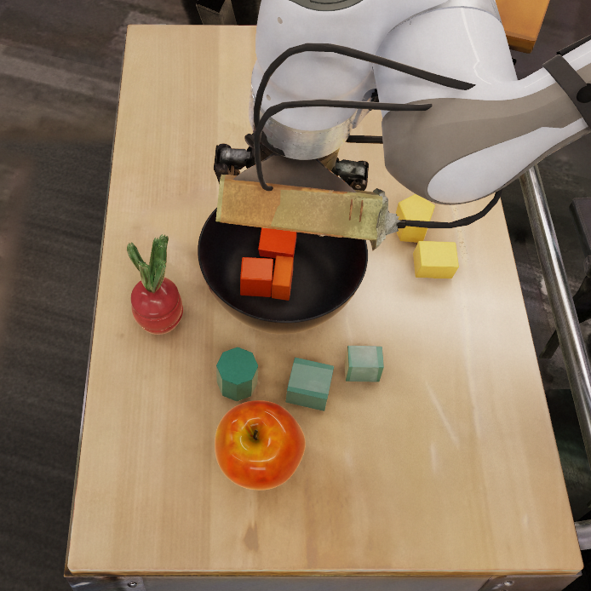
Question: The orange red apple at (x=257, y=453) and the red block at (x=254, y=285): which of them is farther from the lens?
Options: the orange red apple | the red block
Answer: the red block

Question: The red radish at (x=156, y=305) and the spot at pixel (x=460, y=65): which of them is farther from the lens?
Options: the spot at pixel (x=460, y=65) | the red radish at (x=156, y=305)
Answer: the red radish at (x=156, y=305)

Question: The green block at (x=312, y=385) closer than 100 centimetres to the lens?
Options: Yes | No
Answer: Yes

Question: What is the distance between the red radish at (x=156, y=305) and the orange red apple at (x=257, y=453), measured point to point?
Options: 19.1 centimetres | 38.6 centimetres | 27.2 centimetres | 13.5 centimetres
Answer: 19.1 centimetres

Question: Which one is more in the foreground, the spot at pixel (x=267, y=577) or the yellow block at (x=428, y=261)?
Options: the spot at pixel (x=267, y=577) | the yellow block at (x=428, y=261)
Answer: the spot at pixel (x=267, y=577)

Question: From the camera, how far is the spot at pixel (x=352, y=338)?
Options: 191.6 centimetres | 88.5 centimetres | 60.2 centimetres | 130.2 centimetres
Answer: 88.5 centimetres

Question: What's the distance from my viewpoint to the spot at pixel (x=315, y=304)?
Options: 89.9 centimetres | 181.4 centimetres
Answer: 89.9 centimetres

